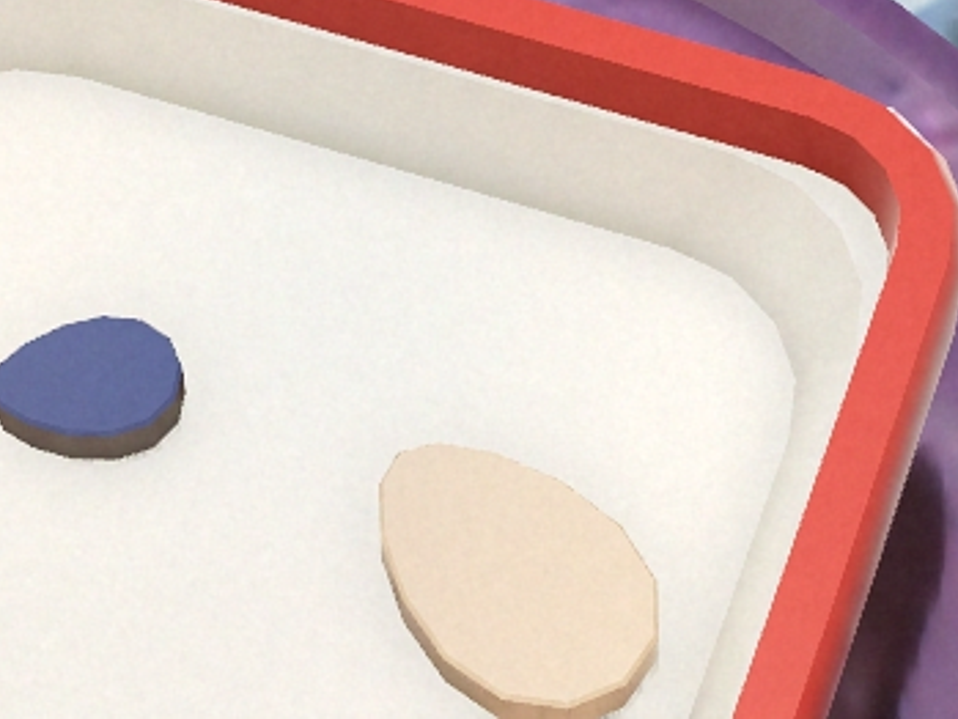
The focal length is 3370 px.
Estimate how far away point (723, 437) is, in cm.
26.1
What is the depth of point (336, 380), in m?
0.264
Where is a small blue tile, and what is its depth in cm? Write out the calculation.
Position in the image: (64, 407)
Opposite edges: (72, 324), (104, 460)
Span in the image = sqrt((104 - 72)^2 + (460 - 324)^2) = 140 px
Physical span: about 1.1 cm
Distance = focal length * physical span / span in the image = 3370 * 1.1 / 140 = 26.5 cm
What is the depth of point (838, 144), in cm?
25.9
